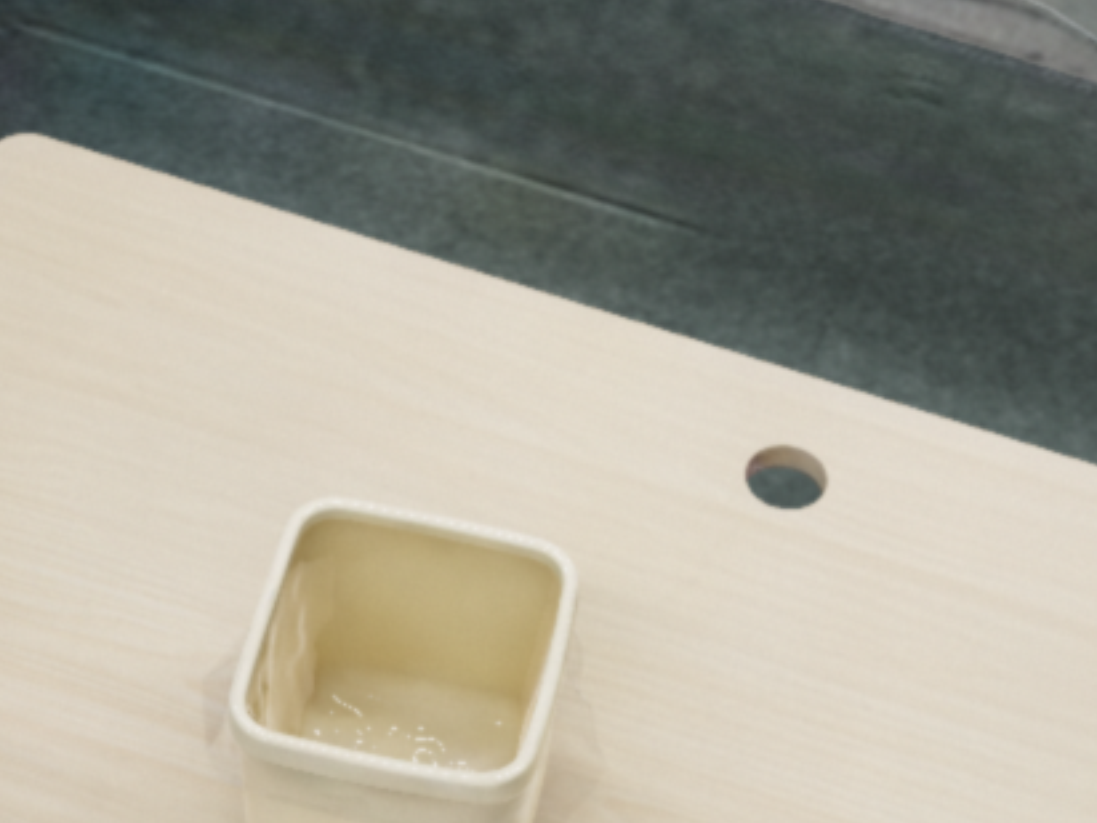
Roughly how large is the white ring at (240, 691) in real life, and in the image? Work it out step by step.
Physical span ≈ 16.1 cm
Opposite edges: (253, 616), (561, 685)
Apparent span = √((561 − 253)² + (685 − 616)²) = 316 px
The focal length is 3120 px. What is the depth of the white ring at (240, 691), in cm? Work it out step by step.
Depth = focal length × physical span ÷ apparent span = 3120 × 16.1 ÷ 316 = 159.0 cm
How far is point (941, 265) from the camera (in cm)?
286.0
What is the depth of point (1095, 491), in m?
1.90
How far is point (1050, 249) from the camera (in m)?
2.89
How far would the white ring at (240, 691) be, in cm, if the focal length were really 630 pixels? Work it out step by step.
Depth = focal length × physical span ÷ apparent span = 630 × 16.1 ÷ 316 = 32.1 cm
